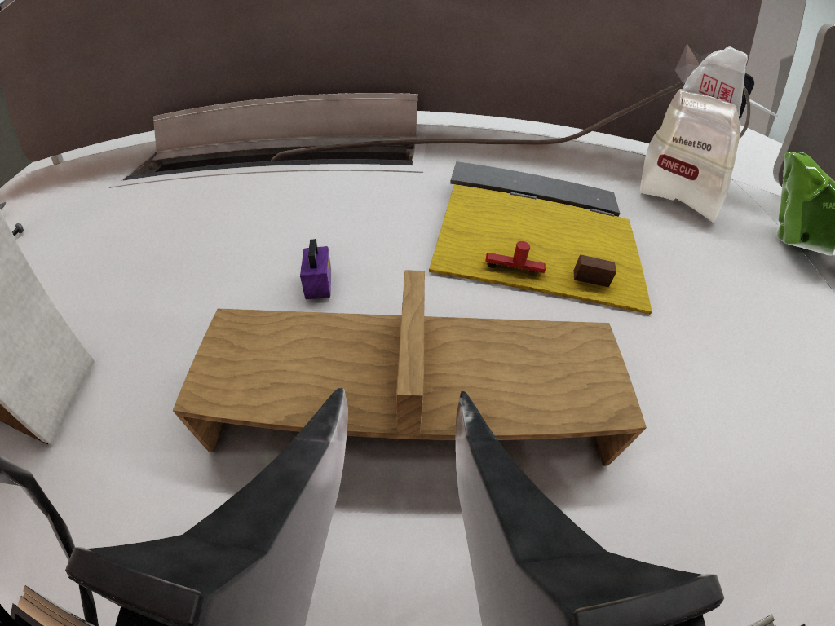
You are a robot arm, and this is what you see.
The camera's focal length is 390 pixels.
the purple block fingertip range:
0.138 m
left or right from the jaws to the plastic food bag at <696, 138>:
Right
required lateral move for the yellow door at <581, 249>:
Right
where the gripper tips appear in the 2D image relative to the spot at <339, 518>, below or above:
Above
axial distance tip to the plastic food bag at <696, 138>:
0.266 m
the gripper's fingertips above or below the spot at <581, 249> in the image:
Below
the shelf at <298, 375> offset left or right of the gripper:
0.043 m to the left
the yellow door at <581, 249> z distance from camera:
0.265 m
